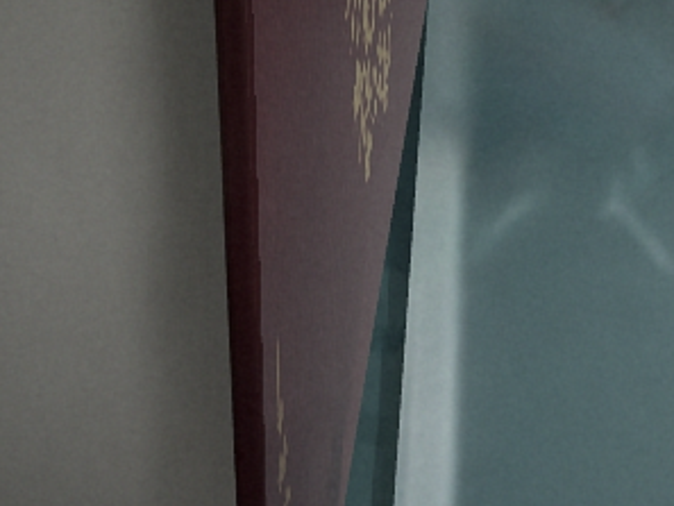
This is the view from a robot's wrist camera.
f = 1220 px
1. Say the depth of the spot at 62,89. Use cm. Reply in plain English.
From where the picture was taken, the spot at 62,89 is about 7.4 centimeters away.
2. is the spot at 287,175 more distant from the lens than the spot at 307,432
(yes/no)
No.
3. How far is it from the spot at 187,355 over to the spot at 330,39, in cm? Reply in plain English.
A straight line from the spot at 187,355 to the spot at 330,39 would be 3.1 centimeters long.
4. How far apart, point to point, are the spot at 62,89 and the spot at 35,429, in cm? Reply in plain English.
The spot at 62,89 and the spot at 35,429 sit about 2.8 centimeters from each other.
5. So how far away from us is the spot at 330,39 in this picture, in cm? Reply in plain English.
From the viewpoint of this photo, the spot at 330,39 is 10.1 centimeters away.
